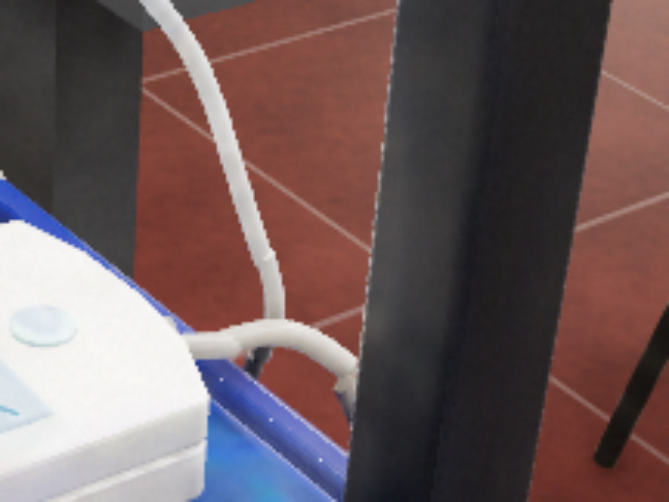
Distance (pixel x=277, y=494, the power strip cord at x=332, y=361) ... 49 millimetres
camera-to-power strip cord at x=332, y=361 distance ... 570 millimetres
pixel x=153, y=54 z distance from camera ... 2471 millimetres
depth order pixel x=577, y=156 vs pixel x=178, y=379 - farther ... Pixel x=178, y=379
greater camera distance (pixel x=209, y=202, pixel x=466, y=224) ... Pixel x=209, y=202
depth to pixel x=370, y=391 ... 477 millimetres
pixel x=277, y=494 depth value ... 535 millimetres
